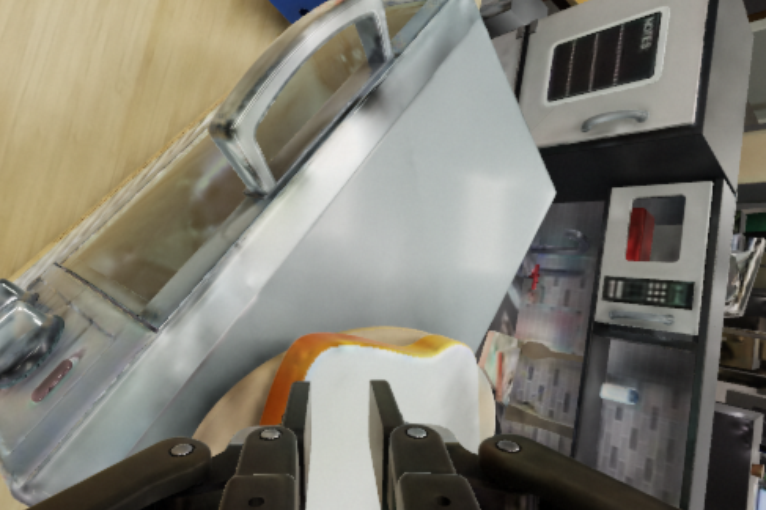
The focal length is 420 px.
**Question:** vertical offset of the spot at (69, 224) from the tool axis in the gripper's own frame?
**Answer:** 64 millimetres up

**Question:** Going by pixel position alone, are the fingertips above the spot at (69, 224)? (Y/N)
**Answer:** N

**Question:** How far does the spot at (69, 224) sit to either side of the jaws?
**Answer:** 231 millimetres to the left

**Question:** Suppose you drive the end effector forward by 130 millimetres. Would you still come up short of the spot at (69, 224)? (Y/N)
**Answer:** Y

